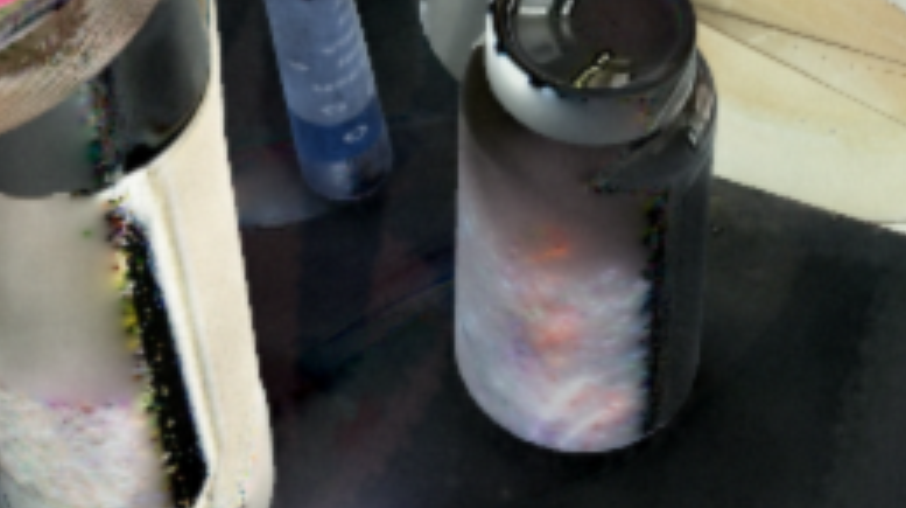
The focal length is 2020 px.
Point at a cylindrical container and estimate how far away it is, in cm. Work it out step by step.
Location: (557, 348)
Endpoints: (458, 237), (706, 253)
Apparent size = sqrt((706 - 458)**2 + (253 - 237)**2) = 249 px
Actual size ~ 7.3 cm
Distance = focal length * actual size / apparent size = 2020 * 7.3 / 249 = 59.2 cm
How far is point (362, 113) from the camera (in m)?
0.687
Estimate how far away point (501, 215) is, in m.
0.571
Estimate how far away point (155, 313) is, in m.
0.515
